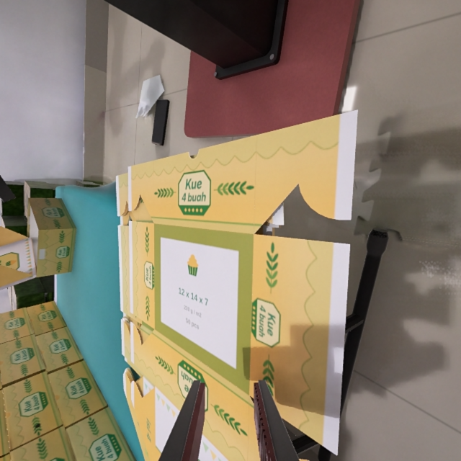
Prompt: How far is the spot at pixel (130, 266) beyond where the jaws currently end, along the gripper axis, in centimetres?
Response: 15.9cm

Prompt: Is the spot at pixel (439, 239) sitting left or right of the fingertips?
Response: right

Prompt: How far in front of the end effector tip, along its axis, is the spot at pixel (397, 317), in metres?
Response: 0.273m

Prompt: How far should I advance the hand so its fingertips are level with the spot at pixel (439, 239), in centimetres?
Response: 21.5cm

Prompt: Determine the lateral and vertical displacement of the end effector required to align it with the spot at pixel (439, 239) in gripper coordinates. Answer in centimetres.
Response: right: 32.0cm and up: 11.8cm

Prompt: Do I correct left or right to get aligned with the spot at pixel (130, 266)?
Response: left

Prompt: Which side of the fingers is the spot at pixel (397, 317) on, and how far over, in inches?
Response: right: 11.2in

